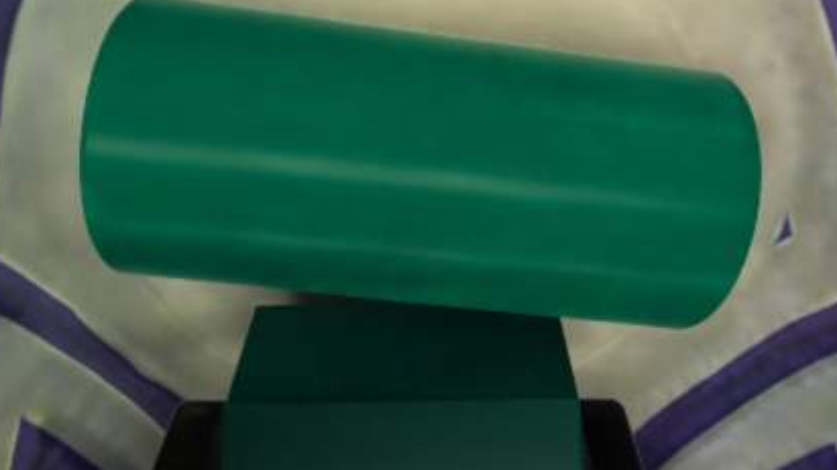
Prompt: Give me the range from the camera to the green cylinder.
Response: about 2.2 inches

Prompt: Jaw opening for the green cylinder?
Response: about 1.0 inches

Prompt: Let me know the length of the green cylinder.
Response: about 2.3 inches

